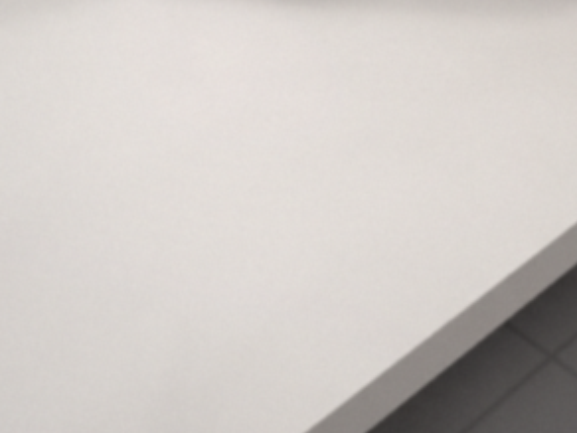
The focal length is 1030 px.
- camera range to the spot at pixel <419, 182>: 40 cm
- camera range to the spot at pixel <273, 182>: 42 cm
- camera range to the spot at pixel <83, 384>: 36 cm
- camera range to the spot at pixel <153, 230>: 41 cm
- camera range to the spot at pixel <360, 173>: 41 cm
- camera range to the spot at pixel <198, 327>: 37 cm
